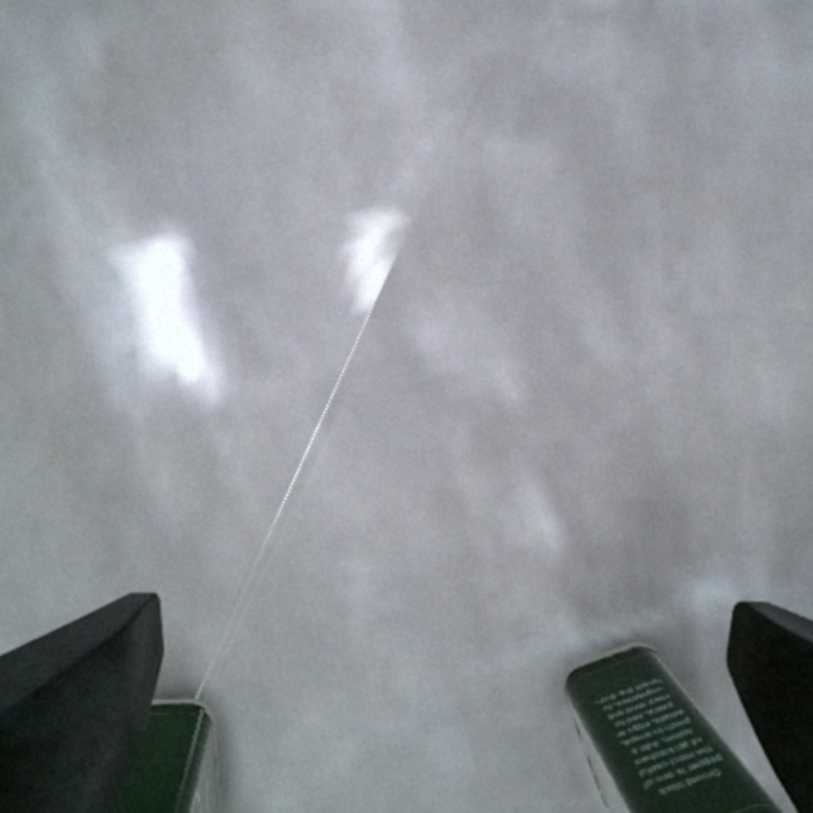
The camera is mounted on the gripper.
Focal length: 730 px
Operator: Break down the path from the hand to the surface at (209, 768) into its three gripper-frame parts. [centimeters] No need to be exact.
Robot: Left: 6 cm, down: 10 cm, forward: 10 cm.
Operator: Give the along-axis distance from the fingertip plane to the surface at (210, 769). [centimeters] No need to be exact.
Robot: Approximately 10 cm.
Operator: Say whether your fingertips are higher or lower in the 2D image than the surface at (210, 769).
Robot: Higher.
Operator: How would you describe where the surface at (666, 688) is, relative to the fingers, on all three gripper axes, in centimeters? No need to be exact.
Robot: Right: 7 cm, down: 7 cm, forward: 10 cm.
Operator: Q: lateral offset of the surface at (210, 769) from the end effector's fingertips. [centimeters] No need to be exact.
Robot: Left: 6 cm.
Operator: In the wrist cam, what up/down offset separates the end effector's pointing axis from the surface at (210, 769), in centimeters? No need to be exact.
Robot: Down: 10 cm.
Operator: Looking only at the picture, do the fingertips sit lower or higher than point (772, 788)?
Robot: Higher.
